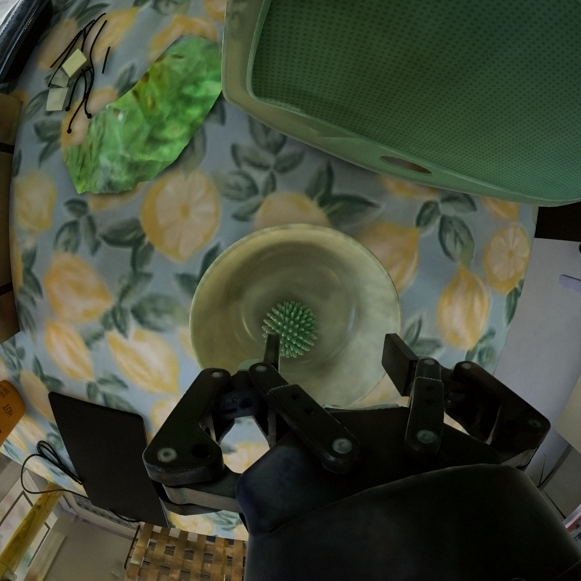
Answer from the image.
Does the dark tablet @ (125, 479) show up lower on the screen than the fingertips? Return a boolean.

True.

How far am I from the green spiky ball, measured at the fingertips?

Looks like 4.6 centimeters.

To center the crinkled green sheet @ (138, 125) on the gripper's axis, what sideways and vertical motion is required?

Shift 15.2 centimeters left and 16.2 centimeters up.

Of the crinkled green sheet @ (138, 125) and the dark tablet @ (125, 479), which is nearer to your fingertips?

Closest is the crinkled green sheet.

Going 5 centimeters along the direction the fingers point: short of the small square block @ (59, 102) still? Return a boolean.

True

